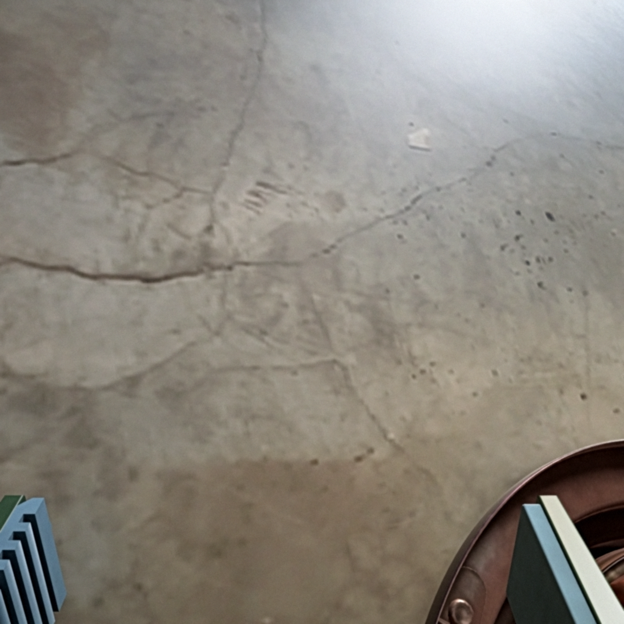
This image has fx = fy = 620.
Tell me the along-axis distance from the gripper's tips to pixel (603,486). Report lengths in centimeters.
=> 6.6
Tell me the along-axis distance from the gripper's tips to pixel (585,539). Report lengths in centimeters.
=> 5.9
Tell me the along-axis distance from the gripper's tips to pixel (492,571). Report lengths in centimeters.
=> 3.8
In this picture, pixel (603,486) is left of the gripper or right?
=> right
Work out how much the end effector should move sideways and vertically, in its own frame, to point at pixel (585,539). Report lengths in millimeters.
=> right 91, down 57
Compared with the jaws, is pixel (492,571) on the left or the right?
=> right
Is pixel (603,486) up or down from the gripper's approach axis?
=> down
